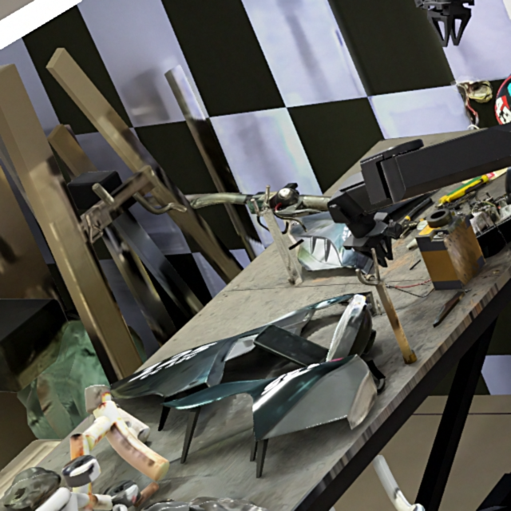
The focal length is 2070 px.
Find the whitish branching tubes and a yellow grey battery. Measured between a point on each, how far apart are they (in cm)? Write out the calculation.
Whitish branching tubes: at (112, 425), depth ≈ 413.0 cm
Yellow grey battery: at (456, 243), depth ≈ 439.2 cm
Offset in the image plane ≈ 79.9 cm
Depth offset = 439.2 − 413.0 = 26.2 cm
Straight-line distance = √(offset in the image plane² + depth offset²) = √(79.9² + 26.2²) = 84.1 cm
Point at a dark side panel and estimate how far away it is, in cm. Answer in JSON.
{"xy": [350, 383], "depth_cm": 405.1}
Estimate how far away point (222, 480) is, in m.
4.03
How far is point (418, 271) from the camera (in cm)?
456.8
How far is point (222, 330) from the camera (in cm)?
468.9
